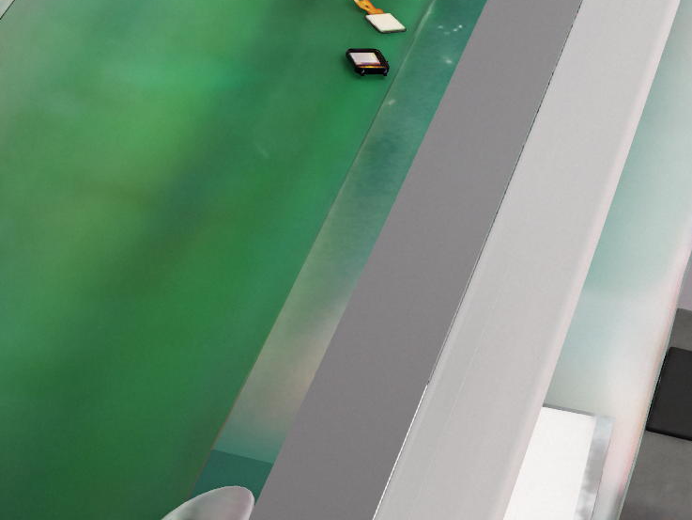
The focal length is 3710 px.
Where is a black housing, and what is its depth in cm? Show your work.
Position in the image: (368, 59)
Opposite edges: (348, 62), (387, 62)
Apparent span = 387 - 348 = 39 px
Real span ≈ 4.1 cm
Depth = focal length · real span / apparent span = 3710 · 4.1 / 39 = 390.0 cm
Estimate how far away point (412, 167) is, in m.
2.285
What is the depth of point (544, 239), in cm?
223.0
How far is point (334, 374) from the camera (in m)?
2.052
